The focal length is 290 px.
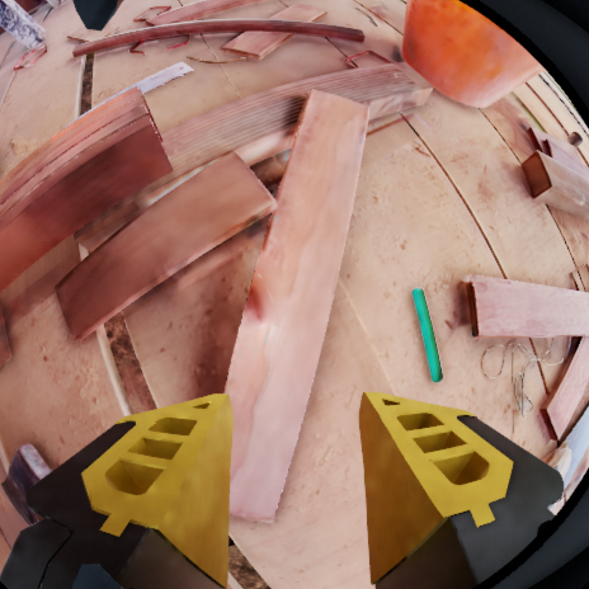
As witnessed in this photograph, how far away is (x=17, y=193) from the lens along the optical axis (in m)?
0.122

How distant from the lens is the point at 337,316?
24.8cm

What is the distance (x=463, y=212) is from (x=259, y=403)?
30.0 cm

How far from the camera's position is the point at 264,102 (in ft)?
0.819

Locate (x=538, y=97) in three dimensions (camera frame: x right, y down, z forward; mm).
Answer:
(656, -515, 441)

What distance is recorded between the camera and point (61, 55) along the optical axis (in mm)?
301

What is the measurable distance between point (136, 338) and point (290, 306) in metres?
0.137

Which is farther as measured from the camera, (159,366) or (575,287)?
(575,287)

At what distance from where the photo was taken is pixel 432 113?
0.330 meters

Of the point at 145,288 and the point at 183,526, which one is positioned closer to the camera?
the point at 183,526

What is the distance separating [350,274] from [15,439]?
0.398 m

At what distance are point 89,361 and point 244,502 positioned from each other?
18.1 centimetres

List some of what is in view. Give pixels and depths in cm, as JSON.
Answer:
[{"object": "long reddish plank", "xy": [264, 387], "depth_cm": 20.4}, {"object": "green stick", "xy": [432, 362], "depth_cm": 24.0}]

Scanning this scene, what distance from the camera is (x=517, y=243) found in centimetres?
29.6

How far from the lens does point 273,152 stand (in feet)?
0.893

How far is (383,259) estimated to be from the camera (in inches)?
10.43

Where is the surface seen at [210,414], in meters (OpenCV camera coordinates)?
(-0.023, 0.033, 0.072)

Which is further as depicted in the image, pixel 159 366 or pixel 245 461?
pixel 159 366
